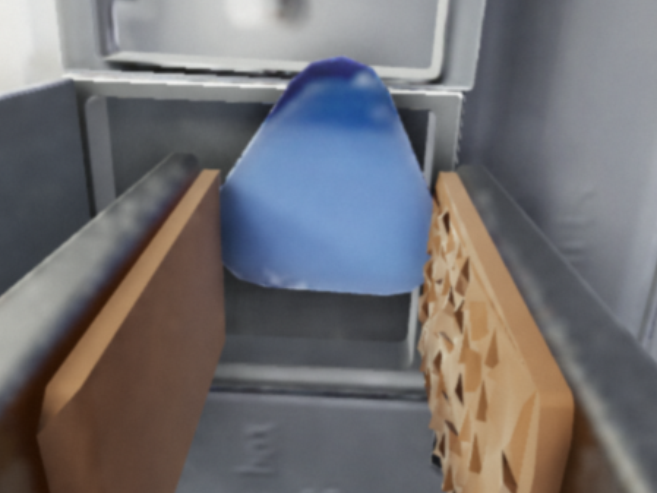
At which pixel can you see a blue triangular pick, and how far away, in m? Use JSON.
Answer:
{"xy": [328, 198], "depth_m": 0.081}

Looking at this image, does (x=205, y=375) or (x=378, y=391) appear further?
(x=378, y=391)

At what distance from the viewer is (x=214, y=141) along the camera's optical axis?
0.092 meters

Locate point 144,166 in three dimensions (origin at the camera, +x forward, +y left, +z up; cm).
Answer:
(9.4, 2.6, 1.1)

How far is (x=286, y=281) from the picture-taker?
0.086 meters

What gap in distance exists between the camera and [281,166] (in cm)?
8.0

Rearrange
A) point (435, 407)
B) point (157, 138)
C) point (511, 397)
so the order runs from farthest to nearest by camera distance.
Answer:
point (157, 138)
point (435, 407)
point (511, 397)

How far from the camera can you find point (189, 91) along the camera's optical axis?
82mm

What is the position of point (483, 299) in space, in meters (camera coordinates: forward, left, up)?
(0.053, -0.012, -0.004)

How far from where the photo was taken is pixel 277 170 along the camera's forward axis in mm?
80

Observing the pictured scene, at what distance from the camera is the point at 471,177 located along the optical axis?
0.076 metres

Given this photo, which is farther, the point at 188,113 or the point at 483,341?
the point at 188,113

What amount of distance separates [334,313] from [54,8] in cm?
5.6

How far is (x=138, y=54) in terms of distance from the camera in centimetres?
8.5

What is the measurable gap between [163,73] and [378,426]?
58 mm

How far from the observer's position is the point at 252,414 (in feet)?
0.322
